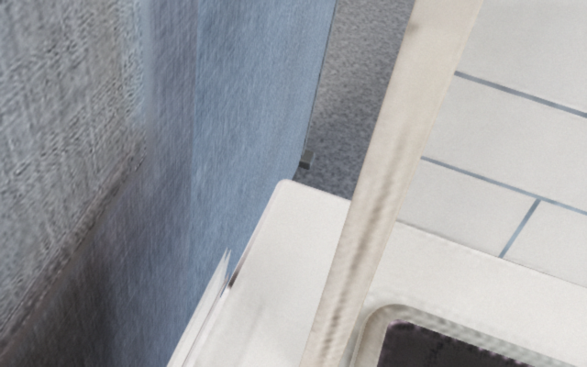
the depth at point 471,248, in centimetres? Roughly 25.1 centimetres
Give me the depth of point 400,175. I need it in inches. Roughly 5.2 inches
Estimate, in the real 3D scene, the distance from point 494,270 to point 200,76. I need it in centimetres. Roughly 22.7 centimetres
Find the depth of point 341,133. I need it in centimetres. Roughly 120.0 centimetres
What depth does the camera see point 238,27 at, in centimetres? Roughly 45.3 centimetres
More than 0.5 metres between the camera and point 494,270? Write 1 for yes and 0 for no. 0
